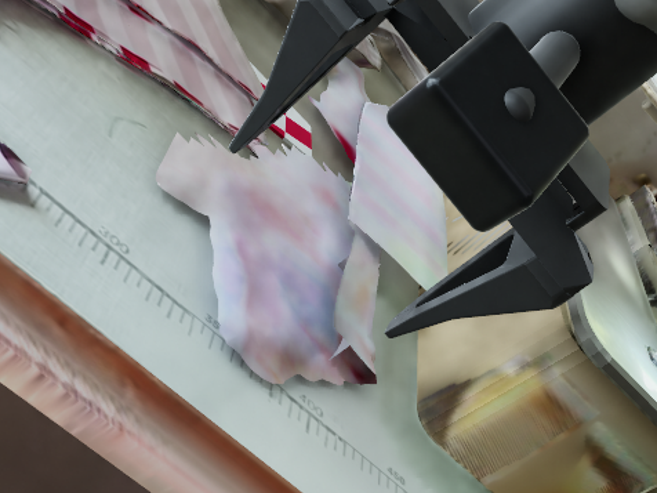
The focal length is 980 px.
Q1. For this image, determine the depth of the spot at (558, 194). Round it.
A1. 0.32 m.

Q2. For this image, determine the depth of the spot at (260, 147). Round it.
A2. 0.47 m.

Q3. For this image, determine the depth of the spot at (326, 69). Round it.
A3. 0.37 m.

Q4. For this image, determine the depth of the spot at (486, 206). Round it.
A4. 0.25 m.

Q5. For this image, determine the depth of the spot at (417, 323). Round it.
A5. 0.37 m.

